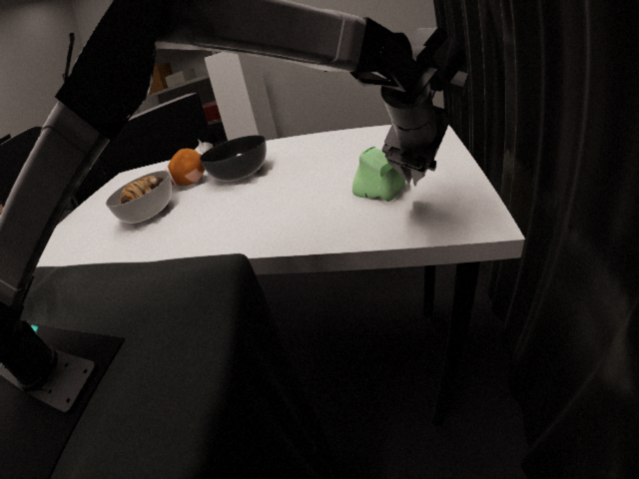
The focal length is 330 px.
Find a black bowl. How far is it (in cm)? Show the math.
Pixel: (219, 156)
Opposite edges: (204, 169), (266, 149)
Size in pixels = sqrt((266 - 204)^2 + (169 - 149)^2) = 65 px
Physical size: about 15.3 cm
Distance = focal length * physical size / size in pixels = 330 * 15.3 / 65 = 77.7 cm
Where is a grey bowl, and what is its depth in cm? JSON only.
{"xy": [145, 202], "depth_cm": 64.0}
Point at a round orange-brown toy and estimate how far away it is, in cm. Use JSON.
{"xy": [182, 168], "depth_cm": 76.5}
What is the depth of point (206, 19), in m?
0.21
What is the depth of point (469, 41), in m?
1.06
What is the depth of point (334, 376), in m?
1.11
